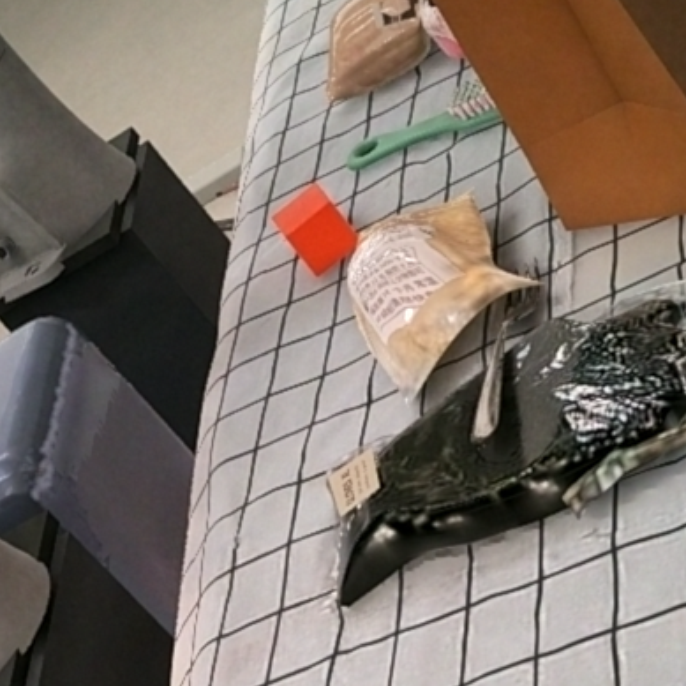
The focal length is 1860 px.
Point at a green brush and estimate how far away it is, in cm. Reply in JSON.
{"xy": [461, 106], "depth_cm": 118.2}
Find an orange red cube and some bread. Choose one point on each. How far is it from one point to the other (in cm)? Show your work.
Orange red cube: at (321, 247), depth ~ 116.2 cm
Bread: at (434, 290), depth ~ 98.7 cm
Difference in the image plane ~ 7.4 cm
Depth difference = 116.2 - 98.7 = 17.5 cm
Distance = sqrt(difference in the image plane**2 + depth difference**2) = sqrt(7.4**2 + 17.5**2) = 19.0 cm
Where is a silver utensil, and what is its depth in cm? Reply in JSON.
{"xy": [487, 402], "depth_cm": 89.5}
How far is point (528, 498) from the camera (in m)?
0.855
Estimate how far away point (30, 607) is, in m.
1.067
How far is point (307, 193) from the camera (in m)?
1.176
